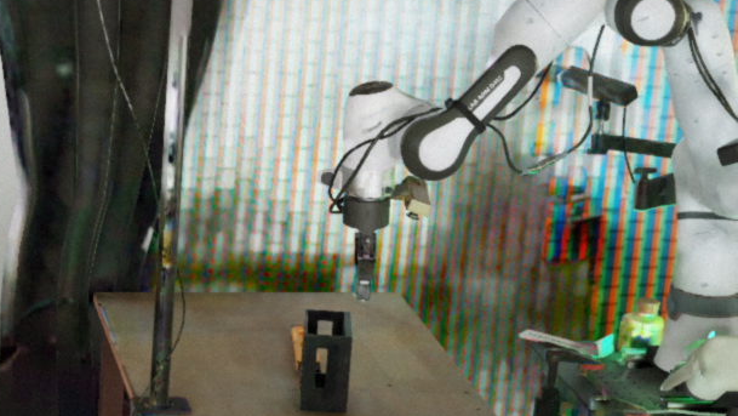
Prompt: Before I pick it up, is the black box at pixel <325, 395> wider than 0.063 m?
Response: Yes

Prompt: From this vantage point, how far off is the black box at pixel <325, 395>?
Response: 3.65 m

